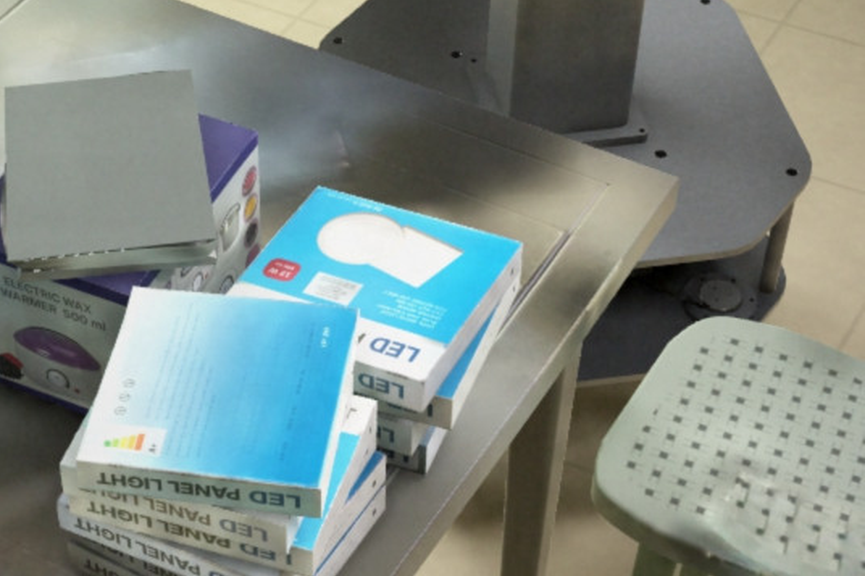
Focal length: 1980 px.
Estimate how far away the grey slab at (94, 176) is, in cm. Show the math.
Real span ≈ 15.5 cm
Edges: (3, 186), (204, 165)
Span in pixels = √((204 − 3)² + (186 − 165)²) = 202 px
Depth = focal length × real span / span in pixels = 1980 × 15.5 / 202 = 151.9 cm
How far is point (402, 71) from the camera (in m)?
2.34
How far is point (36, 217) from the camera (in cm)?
148.8
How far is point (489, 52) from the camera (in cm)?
227.8
